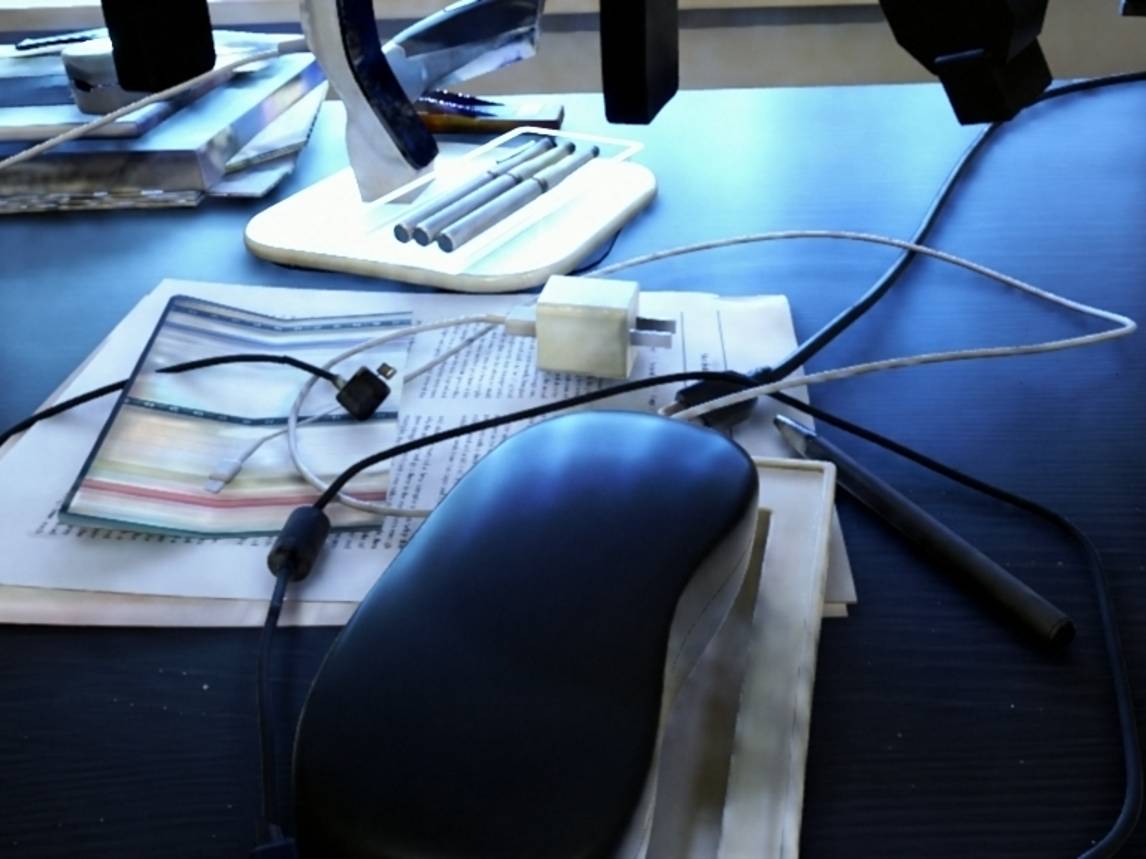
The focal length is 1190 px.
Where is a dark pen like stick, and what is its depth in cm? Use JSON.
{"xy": [858, 485], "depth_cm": 38.2}
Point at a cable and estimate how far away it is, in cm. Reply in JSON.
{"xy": [711, 404], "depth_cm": 40.4}
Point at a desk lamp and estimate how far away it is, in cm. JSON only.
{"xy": [291, 236], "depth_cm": 57.8}
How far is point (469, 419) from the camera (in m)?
0.438
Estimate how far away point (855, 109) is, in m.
0.767
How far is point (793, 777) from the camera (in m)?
0.265
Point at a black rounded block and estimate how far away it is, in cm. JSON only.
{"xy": [549, 557], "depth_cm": 26.8}
